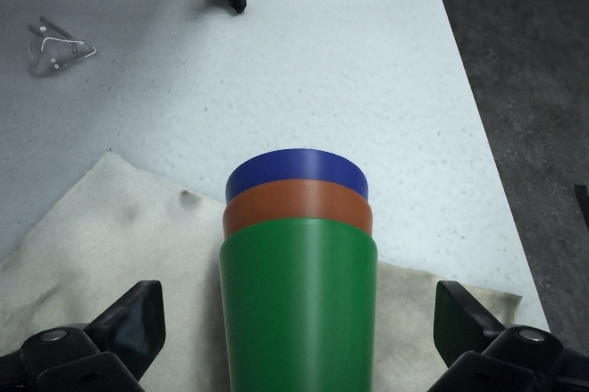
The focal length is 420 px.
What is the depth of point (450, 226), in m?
0.277
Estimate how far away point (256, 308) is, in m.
0.167
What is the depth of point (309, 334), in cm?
15.9
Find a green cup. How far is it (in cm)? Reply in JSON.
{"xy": [287, 352], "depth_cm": 15.7}
